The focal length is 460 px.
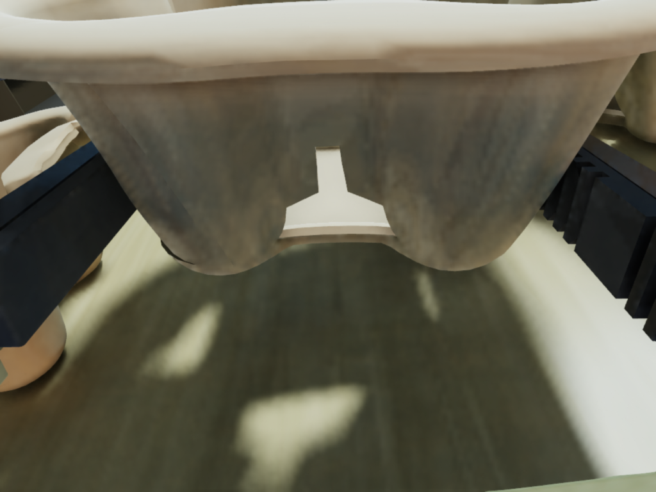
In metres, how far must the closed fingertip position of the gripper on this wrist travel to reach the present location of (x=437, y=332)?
0.045

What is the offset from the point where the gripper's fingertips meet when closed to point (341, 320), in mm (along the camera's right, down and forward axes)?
(2, 39, 11)

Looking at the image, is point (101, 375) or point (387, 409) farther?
point (101, 375)

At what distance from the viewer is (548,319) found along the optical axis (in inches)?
3.69

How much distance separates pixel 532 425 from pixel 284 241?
0.177 ft

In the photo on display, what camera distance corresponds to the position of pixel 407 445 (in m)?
0.079

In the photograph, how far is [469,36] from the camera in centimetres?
3.6

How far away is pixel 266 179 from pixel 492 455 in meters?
0.057

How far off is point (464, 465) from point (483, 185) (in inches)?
1.79

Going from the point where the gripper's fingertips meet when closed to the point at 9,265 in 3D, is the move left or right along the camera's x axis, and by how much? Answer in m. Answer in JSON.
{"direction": "left", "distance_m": 0.037}

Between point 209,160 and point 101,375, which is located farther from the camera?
point 101,375

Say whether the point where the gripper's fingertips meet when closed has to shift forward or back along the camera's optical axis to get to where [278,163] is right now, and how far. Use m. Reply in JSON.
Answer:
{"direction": "back", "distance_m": 0.030}

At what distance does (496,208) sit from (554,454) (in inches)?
1.60

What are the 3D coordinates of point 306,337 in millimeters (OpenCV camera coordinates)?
(-5, 21, 106)

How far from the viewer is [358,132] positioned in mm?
63

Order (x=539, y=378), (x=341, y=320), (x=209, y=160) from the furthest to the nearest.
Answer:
(x=341, y=320), (x=539, y=378), (x=209, y=160)

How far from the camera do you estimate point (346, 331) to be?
0.104 meters

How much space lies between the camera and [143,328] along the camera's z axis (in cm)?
12.3

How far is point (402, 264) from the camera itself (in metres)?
0.119

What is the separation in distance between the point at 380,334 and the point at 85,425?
0.222ft

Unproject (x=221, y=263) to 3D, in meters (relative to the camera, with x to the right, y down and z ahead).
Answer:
(-0.018, 0.003, 0.078)

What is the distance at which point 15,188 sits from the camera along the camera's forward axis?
9.7 cm

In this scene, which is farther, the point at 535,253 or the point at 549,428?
the point at 535,253

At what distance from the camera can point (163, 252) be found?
15.4 cm

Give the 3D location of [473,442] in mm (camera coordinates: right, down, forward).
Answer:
(24, 33, 77)

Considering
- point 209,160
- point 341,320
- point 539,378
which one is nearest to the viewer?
point 209,160

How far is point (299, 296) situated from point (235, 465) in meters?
0.045
